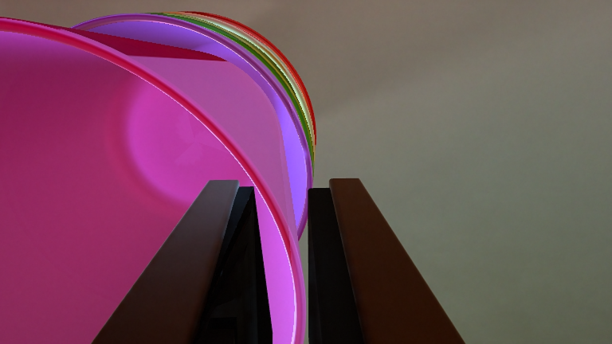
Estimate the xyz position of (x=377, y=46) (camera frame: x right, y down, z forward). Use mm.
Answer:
(33, -59, 217)

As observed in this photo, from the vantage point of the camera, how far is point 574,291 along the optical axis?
25.7 centimetres

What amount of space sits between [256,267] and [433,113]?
0.182 m

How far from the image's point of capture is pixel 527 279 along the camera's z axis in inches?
10.07

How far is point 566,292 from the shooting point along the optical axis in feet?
0.845

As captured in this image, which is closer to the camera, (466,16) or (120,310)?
(120,310)

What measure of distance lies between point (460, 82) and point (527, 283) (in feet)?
0.394

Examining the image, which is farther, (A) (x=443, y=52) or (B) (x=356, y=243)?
(A) (x=443, y=52)

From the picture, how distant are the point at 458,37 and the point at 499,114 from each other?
0.141ft

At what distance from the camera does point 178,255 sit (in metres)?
0.044

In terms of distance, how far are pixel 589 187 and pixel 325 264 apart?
240 millimetres

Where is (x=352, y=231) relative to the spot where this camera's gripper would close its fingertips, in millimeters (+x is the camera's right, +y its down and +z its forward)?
(8, -8, -19)

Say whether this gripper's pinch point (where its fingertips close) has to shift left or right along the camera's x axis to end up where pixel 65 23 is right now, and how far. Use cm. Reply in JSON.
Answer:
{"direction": "left", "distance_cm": 11.1}

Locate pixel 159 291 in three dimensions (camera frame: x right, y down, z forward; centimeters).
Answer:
(-1.2, 1.0, 3.8)

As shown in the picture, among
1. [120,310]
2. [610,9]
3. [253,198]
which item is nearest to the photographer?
[120,310]

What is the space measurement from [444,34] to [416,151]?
57mm

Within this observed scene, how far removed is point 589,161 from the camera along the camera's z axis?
0.760 feet

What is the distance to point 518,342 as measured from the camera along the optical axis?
0.886 ft

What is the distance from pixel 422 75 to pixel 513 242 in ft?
0.342

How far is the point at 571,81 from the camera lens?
0.219 meters

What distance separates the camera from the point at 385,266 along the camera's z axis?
0.042m

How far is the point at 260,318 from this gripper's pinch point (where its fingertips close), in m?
0.008

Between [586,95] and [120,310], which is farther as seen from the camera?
[586,95]

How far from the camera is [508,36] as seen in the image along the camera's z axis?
0.213 meters

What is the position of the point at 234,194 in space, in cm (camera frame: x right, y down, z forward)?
(-0.9, 0.3, 6.0)

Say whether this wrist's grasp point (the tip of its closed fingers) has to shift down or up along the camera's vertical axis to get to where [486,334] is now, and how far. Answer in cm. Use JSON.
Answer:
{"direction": "down", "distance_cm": 8.0}

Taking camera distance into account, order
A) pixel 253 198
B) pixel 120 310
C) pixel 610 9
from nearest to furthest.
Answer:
pixel 120 310 → pixel 253 198 → pixel 610 9
